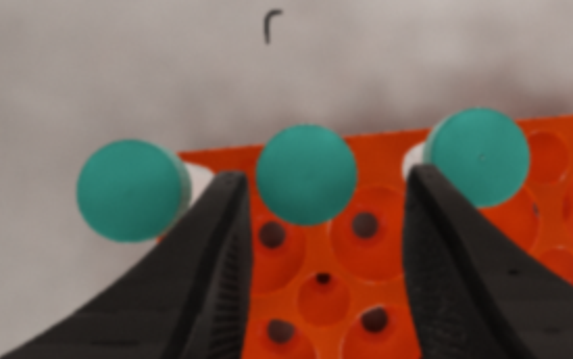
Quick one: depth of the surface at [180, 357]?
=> Approx. 6.4 cm.
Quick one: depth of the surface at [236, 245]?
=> Approx. 10.4 cm.
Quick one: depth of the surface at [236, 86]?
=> Approx. 24.5 cm.
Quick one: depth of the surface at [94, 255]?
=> Approx. 24.7 cm.
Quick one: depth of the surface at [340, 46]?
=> Approx. 24.3 cm.
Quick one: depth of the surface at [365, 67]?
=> Approx. 24.3 cm.
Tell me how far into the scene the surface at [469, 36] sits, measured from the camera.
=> Approx. 24.0 cm.
